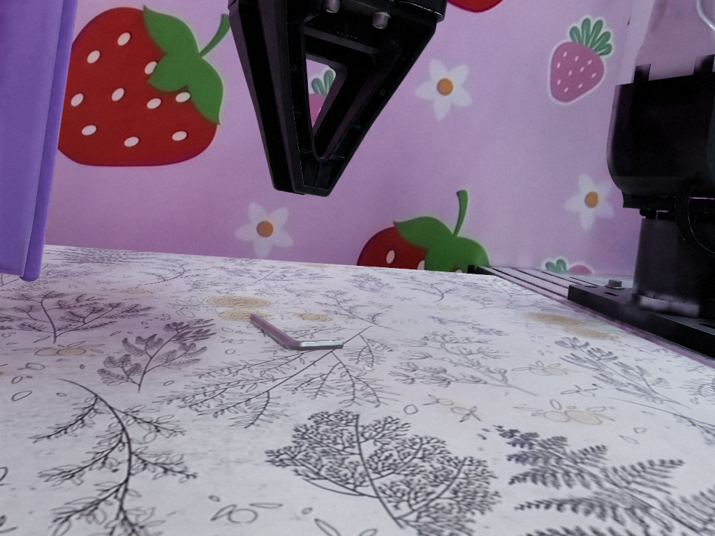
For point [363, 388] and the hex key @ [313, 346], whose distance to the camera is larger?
the hex key @ [313, 346]

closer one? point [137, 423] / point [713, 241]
point [137, 423]

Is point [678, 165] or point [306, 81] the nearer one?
point [306, 81]

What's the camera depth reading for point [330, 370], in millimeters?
~239 millimetres

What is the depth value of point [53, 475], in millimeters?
~138 millimetres

